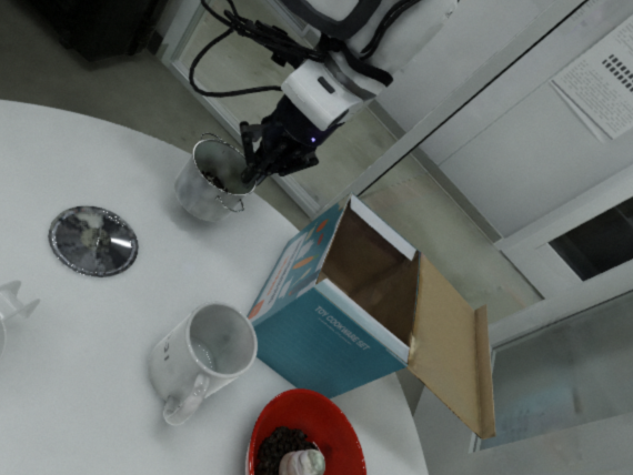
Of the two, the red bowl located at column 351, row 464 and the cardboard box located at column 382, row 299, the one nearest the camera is the red bowl.
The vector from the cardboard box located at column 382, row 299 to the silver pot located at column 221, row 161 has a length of 319 mm.
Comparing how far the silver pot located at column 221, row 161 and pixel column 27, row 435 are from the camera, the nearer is pixel column 27, row 435.
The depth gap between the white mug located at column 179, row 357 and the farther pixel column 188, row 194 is 140 mm.
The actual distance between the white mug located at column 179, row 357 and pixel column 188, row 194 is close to 226 mm.
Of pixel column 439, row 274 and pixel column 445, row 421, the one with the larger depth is pixel column 445, row 421.
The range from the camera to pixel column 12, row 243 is 431 mm.
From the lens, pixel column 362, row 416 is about 616 mm away.
